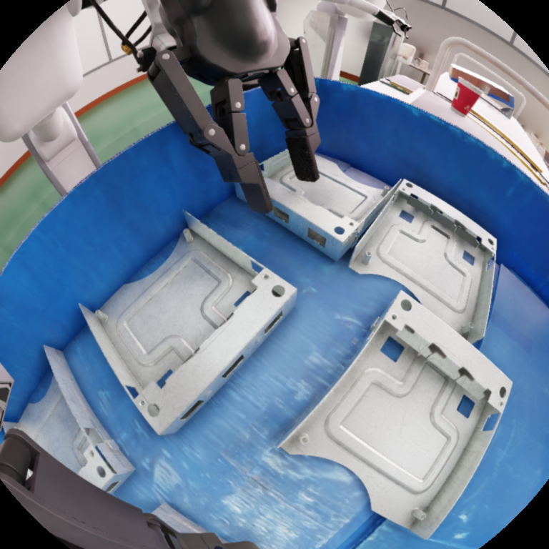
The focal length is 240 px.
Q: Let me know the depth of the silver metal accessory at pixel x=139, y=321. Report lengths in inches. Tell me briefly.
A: It's roughly 5.9 inches from the lens.
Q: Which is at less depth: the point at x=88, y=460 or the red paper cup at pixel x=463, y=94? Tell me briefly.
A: The nearer one is the point at x=88, y=460.
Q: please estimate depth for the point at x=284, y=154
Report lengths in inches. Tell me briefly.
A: Around 8.7 inches.
